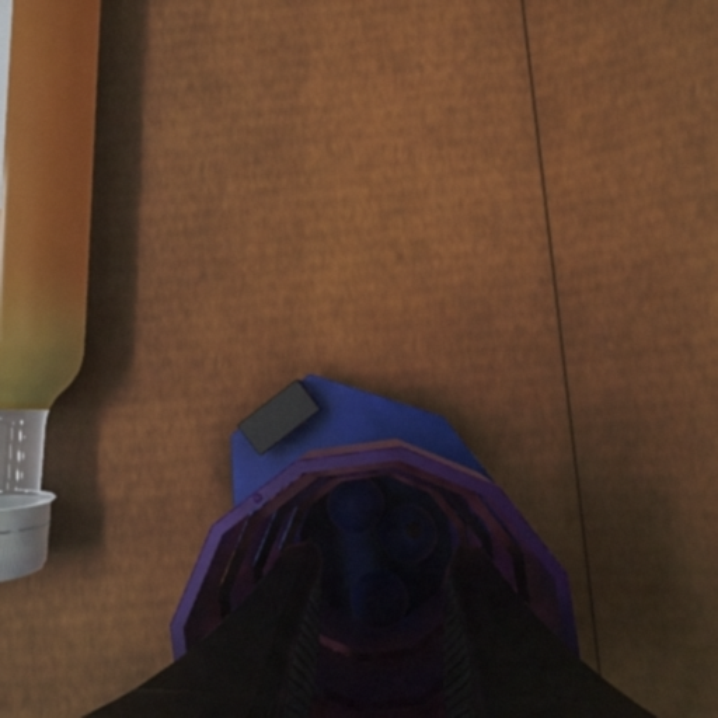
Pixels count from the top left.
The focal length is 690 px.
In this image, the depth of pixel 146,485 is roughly 204 millimetres.
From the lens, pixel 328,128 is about 212 millimetres away.
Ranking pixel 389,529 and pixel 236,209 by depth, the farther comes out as pixel 236,209.
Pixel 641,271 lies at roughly 193 millimetres from the camera.
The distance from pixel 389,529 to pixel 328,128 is 122 millimetres.
